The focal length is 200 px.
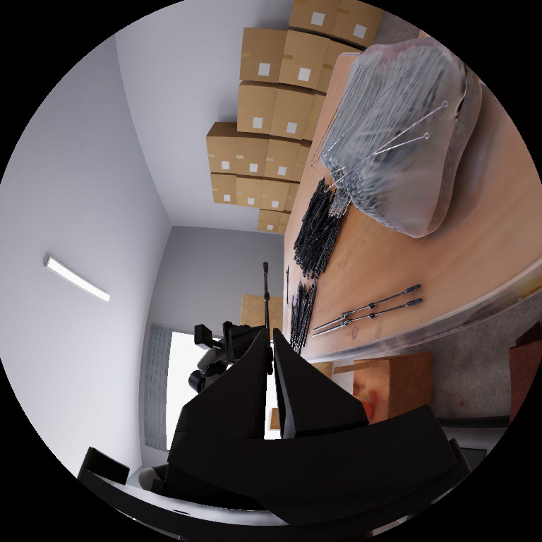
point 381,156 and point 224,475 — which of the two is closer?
point 224,475

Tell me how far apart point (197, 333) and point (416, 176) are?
15.84 inches

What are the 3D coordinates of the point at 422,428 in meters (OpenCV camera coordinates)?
(0.038, 0.040, 0.027)

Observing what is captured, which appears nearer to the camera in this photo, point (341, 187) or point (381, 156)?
point (381, 156)

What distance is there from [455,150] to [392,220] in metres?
0.088

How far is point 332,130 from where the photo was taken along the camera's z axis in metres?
0.202

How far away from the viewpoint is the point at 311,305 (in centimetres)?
50.7

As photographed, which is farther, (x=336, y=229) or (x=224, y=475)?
(x=336, y=229)

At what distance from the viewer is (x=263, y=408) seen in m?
0.080

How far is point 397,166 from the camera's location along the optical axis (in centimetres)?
12.0

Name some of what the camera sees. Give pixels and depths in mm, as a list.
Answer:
- black rod [346,313]: 304 mm

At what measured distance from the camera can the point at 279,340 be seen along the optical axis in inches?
3.56

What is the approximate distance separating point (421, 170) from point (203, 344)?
404 mm

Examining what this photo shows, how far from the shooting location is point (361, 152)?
0.485 ft

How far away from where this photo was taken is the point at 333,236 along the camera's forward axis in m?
0.392

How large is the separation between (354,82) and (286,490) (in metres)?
0.317

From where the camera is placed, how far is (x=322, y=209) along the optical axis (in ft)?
1.342

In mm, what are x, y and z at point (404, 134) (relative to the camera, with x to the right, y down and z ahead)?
(104, -107, 102)
